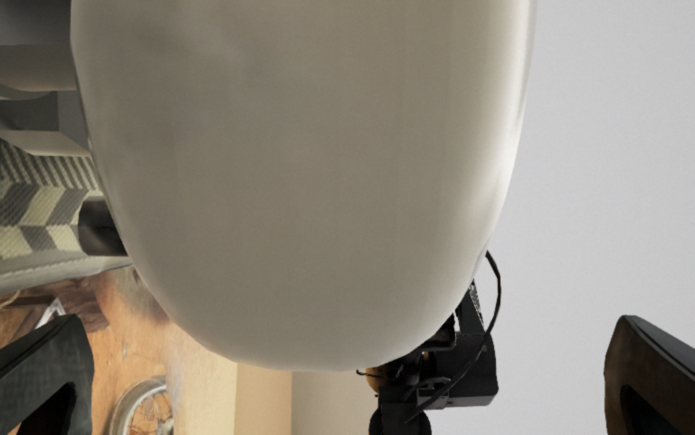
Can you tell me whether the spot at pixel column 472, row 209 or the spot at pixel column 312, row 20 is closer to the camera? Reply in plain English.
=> Looking at the spot at pixel column 472, row 209 and the spot at pixel column 312, row 20, what sits nearer the lens is the spot at pixel column 312, row 20.
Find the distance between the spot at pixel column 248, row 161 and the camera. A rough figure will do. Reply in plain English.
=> The spot at pixel column 248, row 161 sits 8 cm from the camera.
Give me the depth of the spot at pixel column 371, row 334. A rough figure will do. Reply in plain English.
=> The spot at pixel column 371, row 334 has a depth from the camera of 11 cm.
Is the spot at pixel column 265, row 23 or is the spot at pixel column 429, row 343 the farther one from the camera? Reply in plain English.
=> When the spot at pixel column 265, row 23 and the spot at pixel column 429, row 343 are compared by camera distance, the farther is the spot at pixel column 429, row 343.
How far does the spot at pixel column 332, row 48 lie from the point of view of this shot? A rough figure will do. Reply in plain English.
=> From the viewpoint of this photo, the spot at pixel column 332, row 48 is 8 cm away.
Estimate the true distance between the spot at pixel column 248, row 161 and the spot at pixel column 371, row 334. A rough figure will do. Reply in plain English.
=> Measured in 3D, the distance from the spot at pixel column 248, row 161 to the spot at pixel column 371, row 334 is 4 cm.
